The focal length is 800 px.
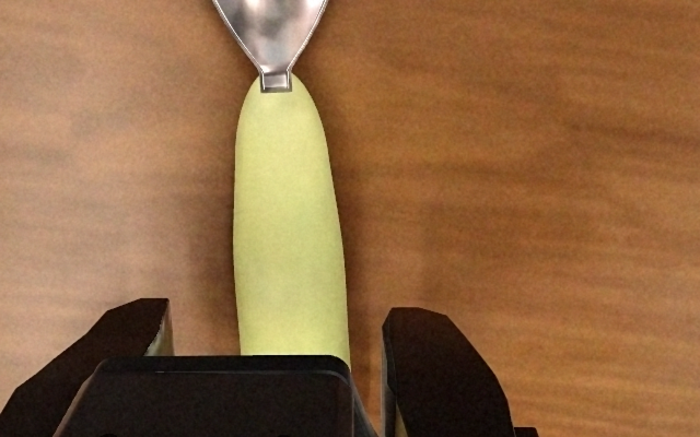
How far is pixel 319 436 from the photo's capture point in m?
0.07

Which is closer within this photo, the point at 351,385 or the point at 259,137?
the point at 351,385

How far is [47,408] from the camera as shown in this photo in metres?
0.12

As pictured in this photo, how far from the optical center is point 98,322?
144 mm

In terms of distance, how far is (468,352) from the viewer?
0.13m

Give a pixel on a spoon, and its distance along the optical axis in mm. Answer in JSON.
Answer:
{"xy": [286, 177], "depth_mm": 147}

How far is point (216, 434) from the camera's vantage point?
74 millimetres

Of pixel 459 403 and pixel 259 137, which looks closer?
pixel 459 403

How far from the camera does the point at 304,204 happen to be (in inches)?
5.85

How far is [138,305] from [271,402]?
0.08 meters

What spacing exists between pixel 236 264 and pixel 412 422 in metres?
0.06

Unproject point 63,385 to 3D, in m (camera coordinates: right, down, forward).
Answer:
(-0.043, 0.025, 0.121)

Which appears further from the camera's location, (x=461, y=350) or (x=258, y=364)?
(x=461, y=350)

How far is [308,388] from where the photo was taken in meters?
0.08

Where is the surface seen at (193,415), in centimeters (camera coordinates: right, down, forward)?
(-1.5, 1.9, 7.6)

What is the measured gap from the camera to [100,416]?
0.249 feet

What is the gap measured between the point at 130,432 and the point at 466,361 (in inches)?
2.60

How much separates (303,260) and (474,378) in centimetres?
4.4
